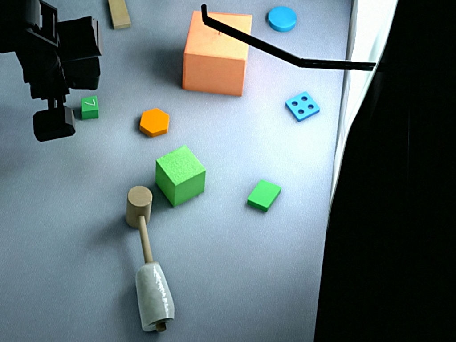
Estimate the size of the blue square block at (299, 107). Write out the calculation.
Actual size ≈ 4.6 cm
Edges: (290, 112), (314, 100)
Size in the image = √((314 − 290)² + (112 − 100)²) = 27 px
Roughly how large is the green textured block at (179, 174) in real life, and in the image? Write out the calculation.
Actual size ≈ 8.3 cm
Edges: (168, 153), (192, 197)
Size in the image = √((192 − 168)² + (197 − 153)²) = 50 px
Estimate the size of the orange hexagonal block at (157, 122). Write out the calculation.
Actual size ≈ 4.6 cm
Edges: (140, 121), (168, 124)
Size in the image = √((168 − 140)² + (124 − 121)²) = 28 px
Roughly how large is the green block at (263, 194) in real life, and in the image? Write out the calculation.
Actual size ≈ 5.0 cm
Edges: (255, 207), (272, 183)
Size in the image = √((272 − 255)² + (207 − 183)²) = 29 px
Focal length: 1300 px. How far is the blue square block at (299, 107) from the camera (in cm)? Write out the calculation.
Depth = focal length × actual size / size in the image = 1300 × 4.6 / 27 = 221.5 cm
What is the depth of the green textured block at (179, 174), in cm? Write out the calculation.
Depth = focal length × actual size / size in the image = 1300 × 8.3 / 50 = 215.8 cm
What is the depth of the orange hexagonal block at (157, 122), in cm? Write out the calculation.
Depth = focal length × actual size / size in the image = 1300 × 4.6 / 28 = 213.6 cm
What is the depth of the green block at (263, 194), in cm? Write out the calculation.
Depth = focal length × actual size / size in the image = 1300 × 5.0 / 29 = 224.1 cm
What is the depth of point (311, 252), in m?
2.047
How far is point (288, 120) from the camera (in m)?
2.196
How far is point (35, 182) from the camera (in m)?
2.093
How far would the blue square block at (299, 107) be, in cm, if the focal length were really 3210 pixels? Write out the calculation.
Depth = focal length × actual size / size in the image = 3210 × 4.6 / 27 = 546.9 cm
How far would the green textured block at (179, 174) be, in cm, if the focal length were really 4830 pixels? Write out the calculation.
Depth = focal length × actual size / size in the image = 4830 × 8.3 / 50 = 801.8 cm
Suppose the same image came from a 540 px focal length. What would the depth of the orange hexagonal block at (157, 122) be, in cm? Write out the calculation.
Depth = focal length × actual size / size in the image = 540 × 4.6 / 28 = 88.7 cm
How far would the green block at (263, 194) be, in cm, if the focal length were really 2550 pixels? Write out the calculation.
Depth = focal length × actual size / size in the image = 2550 × 5.0 / 29 = 439.7 cm
